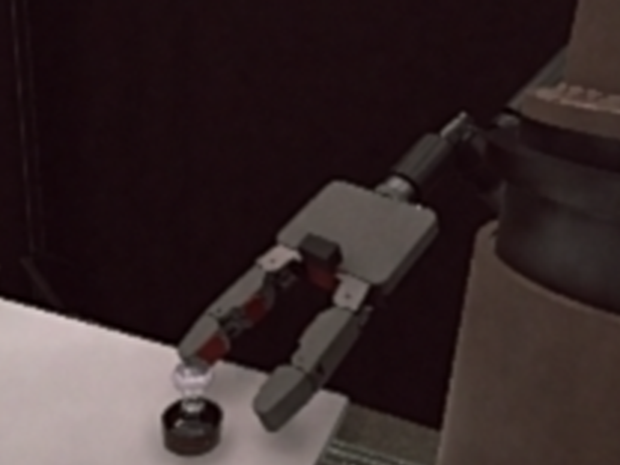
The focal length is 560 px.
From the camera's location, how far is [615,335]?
23.7cm

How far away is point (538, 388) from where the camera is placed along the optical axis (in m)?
0.27

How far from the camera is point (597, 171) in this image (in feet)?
0.76

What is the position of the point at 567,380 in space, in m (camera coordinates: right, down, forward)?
(0.115, 0.064, 0.253)

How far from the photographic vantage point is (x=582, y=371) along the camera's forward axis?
0.25 meters

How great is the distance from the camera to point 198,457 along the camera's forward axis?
0.49 meters

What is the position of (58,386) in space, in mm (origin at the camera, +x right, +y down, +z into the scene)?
(-247, 149, 562)

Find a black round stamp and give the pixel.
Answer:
(195, 421)

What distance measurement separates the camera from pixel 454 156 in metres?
0.68

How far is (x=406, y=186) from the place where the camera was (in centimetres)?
63.7

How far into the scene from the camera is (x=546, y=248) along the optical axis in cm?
26.0
